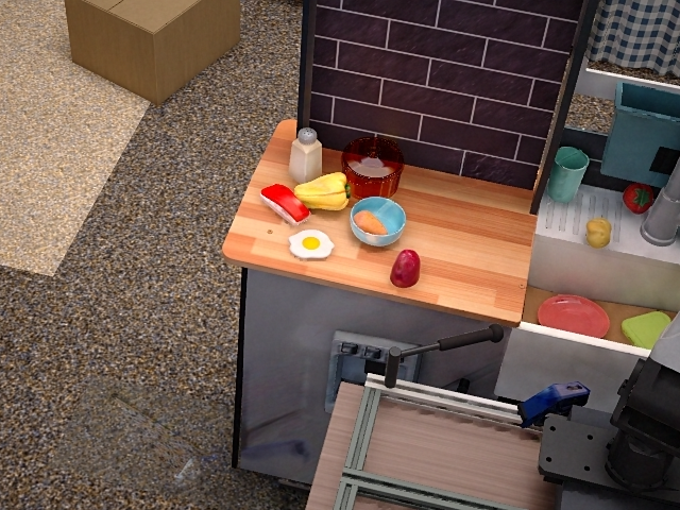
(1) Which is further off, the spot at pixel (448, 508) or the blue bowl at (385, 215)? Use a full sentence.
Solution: Of the spot at pixel (448, 508) and the blue bowl at (385, 215), the camera is farther from the blue bowl at (385, 215).
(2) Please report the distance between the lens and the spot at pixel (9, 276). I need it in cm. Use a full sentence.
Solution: As far as I can tell, the spot at pixel (9, 276) is 209 centimetres from the camera.
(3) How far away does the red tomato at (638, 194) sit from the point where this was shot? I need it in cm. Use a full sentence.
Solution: From where the picture was taken, the red tomato at (638, 194) is about 152 centimetres away.
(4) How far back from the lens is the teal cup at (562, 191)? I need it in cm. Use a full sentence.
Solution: Measured from the camera, the teal cup at (562, 191) is 153 centimetres away.
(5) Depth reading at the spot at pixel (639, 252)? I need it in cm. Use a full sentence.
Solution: Looking through the camera, the spot at pixel (639, 252) is about 149 centimetres away.
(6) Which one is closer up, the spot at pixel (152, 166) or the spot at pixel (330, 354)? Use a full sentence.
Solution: In the depth comparison of the spot at pixel (152, 166) and the spot at pixel (330, 354), the closer one is the spot at pixel (330, 354).
